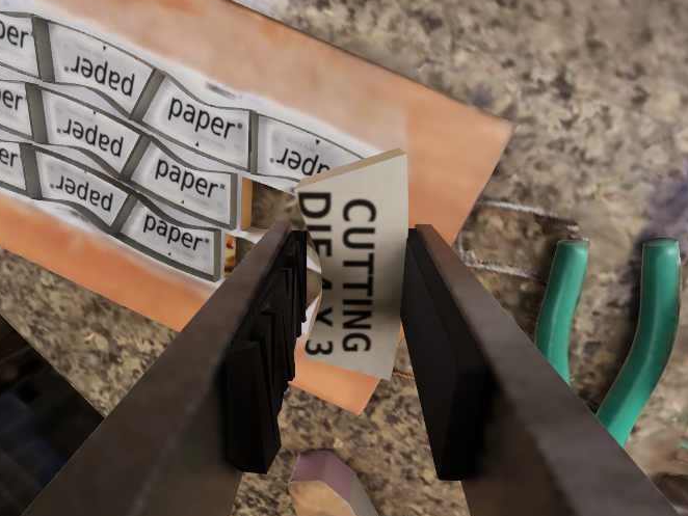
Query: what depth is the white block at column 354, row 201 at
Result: 7.1cm.
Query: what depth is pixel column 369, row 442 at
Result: 20.5cm.
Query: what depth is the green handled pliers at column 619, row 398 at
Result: 16.0cm.
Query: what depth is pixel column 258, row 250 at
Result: 6.5cm.
